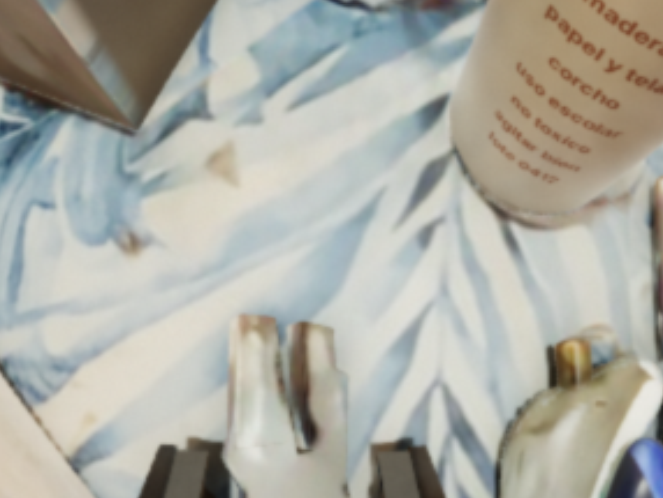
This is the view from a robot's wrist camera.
Q: How long would a straight line from the spot at pixel (392, 431) to the black handled pliers seen at (300, 494) be in mm?
A: It comes to 32 millimetres.
Q: Compute the depth of the black handled pliers seen at (300, 494) in camera coordinates. Use mm.
A: The black handled pliers seen at (300, 494) sits about 128 millimetres away.
Q: Where along the depth axis is the spot at pixel (497, 260), counting from the camera in mm?
A: 157 millimetres from the camera.
Q: If I'm looking through this camera, how far away is the spot at pixel (392, 431) in mm?
A: It's 146 millimetres away.
Q: Is the spot at pixel (318, 33) more than 220 millimetres from where the picture was taken? Yes or no?
A: no
Q: camera to the spot at pixel (10, 156) distance pls
Use mm.
A: The camera is 166 millimetres from the spot at pixel (10, 156).
Q: How far is the spot at pixel (351, 128) from where the picture was taken in mm?
A: About 167 millimetres.
